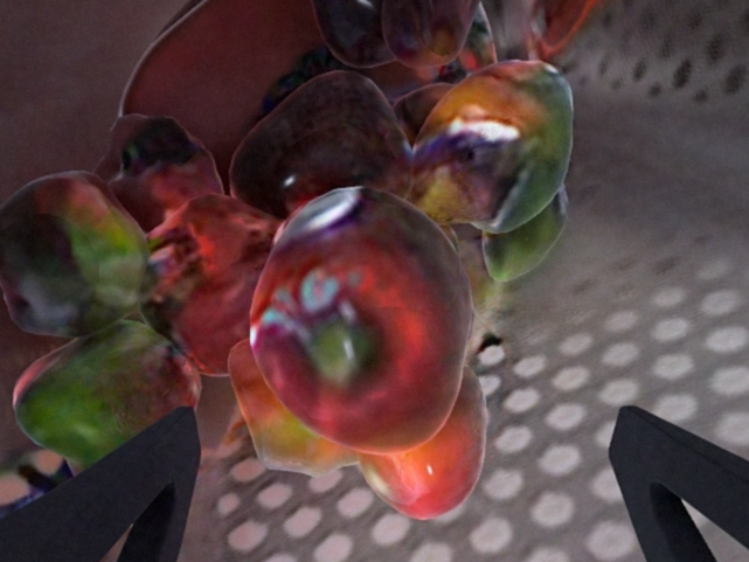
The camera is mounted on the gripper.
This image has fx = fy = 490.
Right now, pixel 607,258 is 23.8 cm from the gripper tips.
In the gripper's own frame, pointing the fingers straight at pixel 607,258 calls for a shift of 13.9 cm right and 4.6 cm down.
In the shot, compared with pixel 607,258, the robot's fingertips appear lower.
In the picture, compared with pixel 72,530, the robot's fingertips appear higher.
